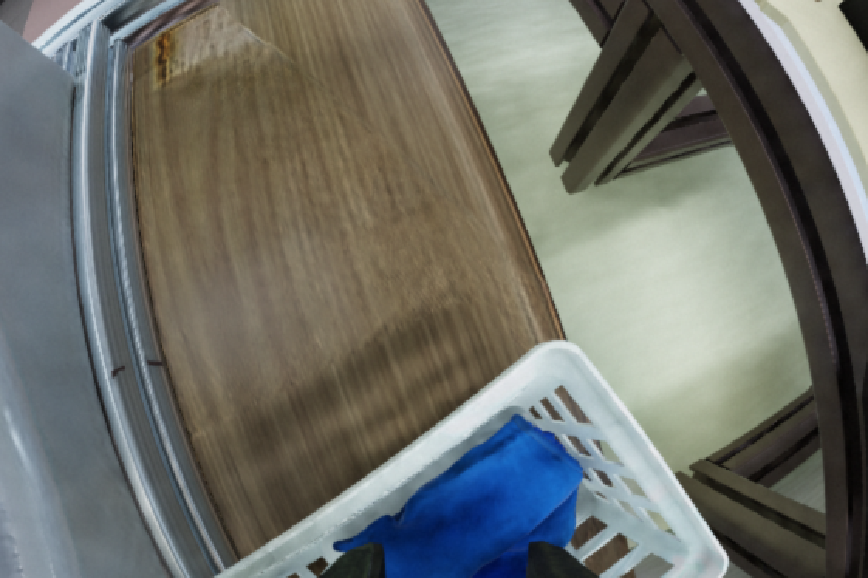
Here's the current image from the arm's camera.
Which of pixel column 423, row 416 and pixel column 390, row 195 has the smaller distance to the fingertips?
If you compare pixel column 423, row 416 and pixel column 390, row 195, the one nearest the gripper jaws is pixel column 423, row 416.
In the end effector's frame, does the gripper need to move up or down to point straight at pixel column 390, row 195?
In the gripper's frame, the vertical direction toward pixel column 390, row 195 is up.
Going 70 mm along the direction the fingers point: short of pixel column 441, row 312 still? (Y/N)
N
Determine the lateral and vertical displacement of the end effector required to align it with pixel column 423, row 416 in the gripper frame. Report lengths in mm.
The sideways and vertical offset from the gripper's axis to pixel column 423, row 416 is 13 mm to the left and 50 mm up.
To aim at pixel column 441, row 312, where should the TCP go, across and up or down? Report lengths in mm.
Lining up the fingers on pixel column 441, row 312 means moving them 6 mm to the left and 91 mm up.
